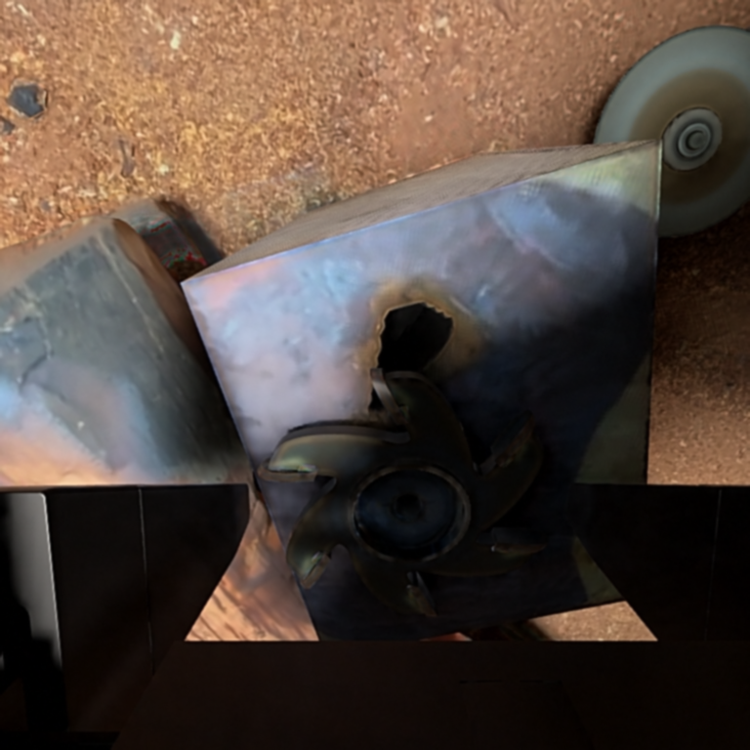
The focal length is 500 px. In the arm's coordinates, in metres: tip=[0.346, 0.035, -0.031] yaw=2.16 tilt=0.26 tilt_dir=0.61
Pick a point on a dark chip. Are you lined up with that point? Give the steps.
Dark chip: pixel (27, 95)
Going straight down, the gripper lands at: (407, 485)
Offset right in the image ≈ -0.207 m
Offset up in the image ≈ 0.117 m
Image right, in the arm's axes = (cos(yaw), sin(yaw)) = (cos(2.16), sin(2.16)) = (-0.556, 0.831)
Image up, in the arm's axes = (-sin(yaw), cos(yaw)) = (-0.831, -0.556)
Move = offset right * image right + offset up * image up = -0.207 * (-0.556, 0.831) + 0.117 * (-0.831, -0.556) = (0.018, -0.237) m
New position = tip + move = (0.346, 0.035) + (0.018, -0.237) = (0.364, -0.202) m
Length of the move = sqrt(0.018^2 + (-0.237)^2) = 0.238 m
Lined up (within 0.02 m)? 0.238 >= 0.02, so no
